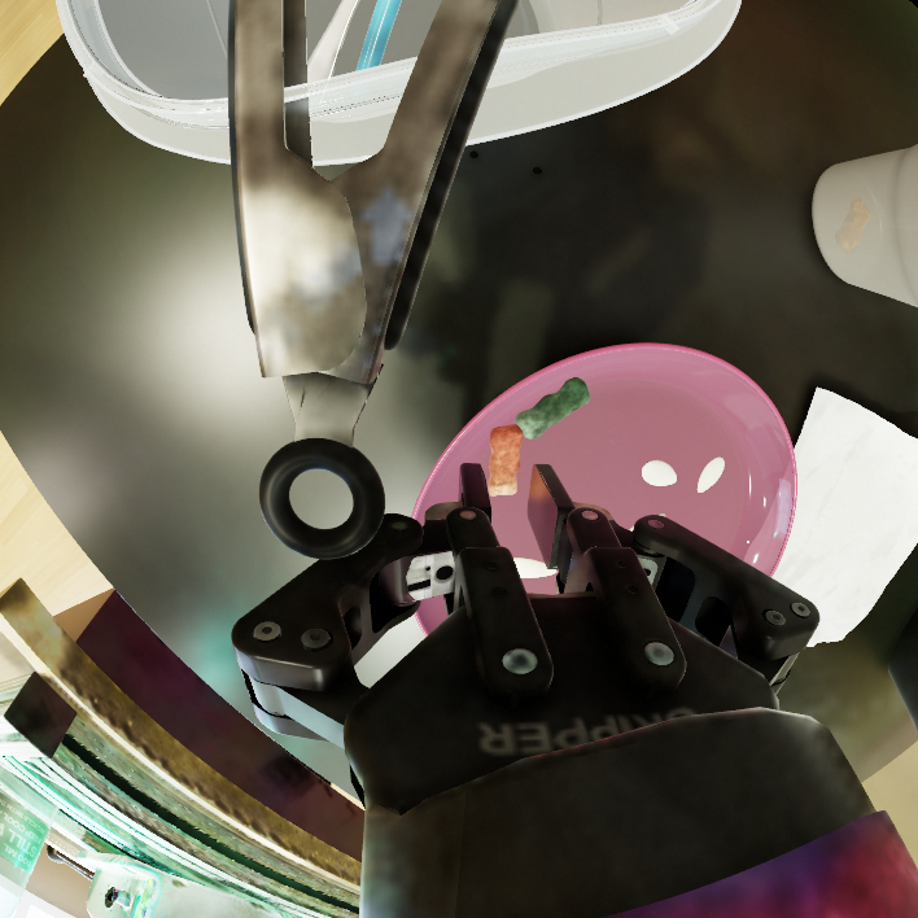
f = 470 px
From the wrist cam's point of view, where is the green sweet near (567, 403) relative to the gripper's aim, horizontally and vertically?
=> right: 2.3cm, up: 3.1cm
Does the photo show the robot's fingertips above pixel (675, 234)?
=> no
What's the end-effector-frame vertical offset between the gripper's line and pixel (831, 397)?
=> up: 4.2cm
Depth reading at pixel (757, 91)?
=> 11.2cm
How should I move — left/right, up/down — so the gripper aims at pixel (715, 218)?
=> right: 8.6cm, up: 10.9cm
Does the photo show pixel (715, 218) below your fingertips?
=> no
